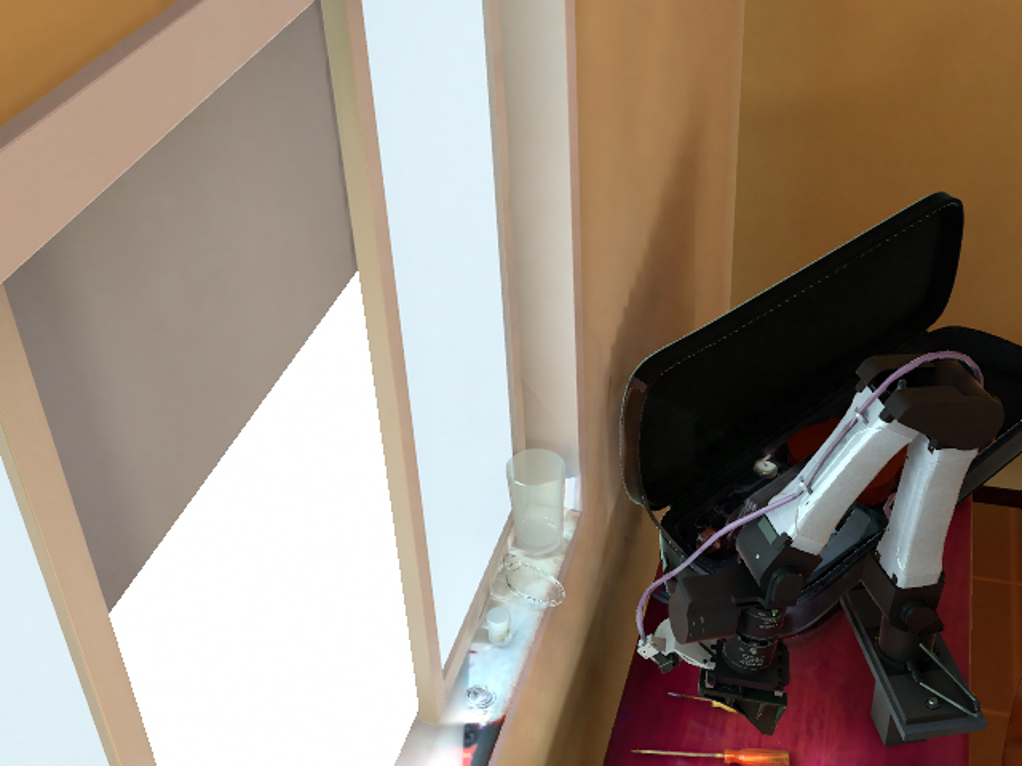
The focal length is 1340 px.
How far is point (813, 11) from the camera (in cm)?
272.6
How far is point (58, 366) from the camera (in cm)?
70.6
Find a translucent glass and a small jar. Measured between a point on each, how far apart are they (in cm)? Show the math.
Translucent glass: at (537, 493), depth ~ 154.1 cm
Small jar: at (503, 619), depth ~ 147.1 cm
Difference in the image plane ~ 13.8 cm
Depth difference = 154.1 - 147.1 = 7.0 cm
Distance = sqrt(difference in the image plane**2 + depth difference**2) = sqrt(13.8**2 + 7.0**2) = 15.5 cm
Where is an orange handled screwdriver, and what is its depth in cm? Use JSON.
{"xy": [765, 758], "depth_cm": 162.9}
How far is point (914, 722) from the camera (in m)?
1.520
